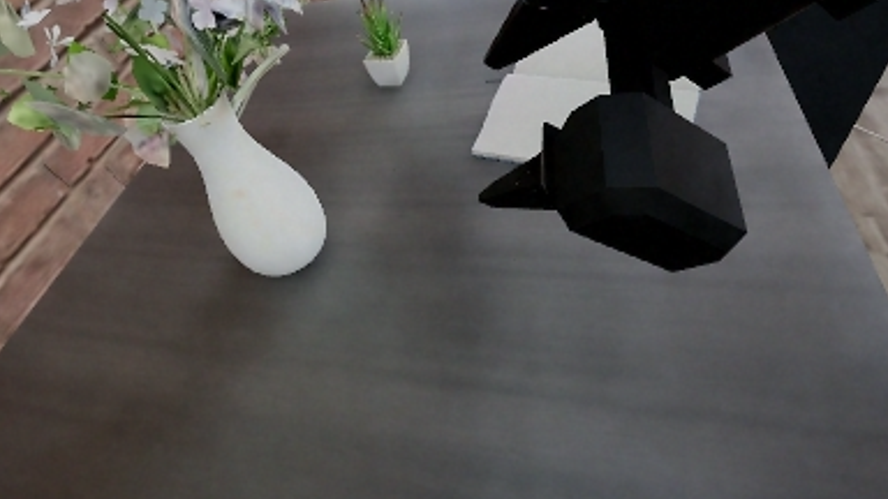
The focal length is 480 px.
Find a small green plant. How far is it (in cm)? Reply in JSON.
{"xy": [385, 68], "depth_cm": 67.4}
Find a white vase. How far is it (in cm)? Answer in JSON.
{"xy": [253, 220], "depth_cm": 44.0}
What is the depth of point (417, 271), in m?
0.475
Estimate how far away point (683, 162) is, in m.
0.142
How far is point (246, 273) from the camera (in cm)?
53.5
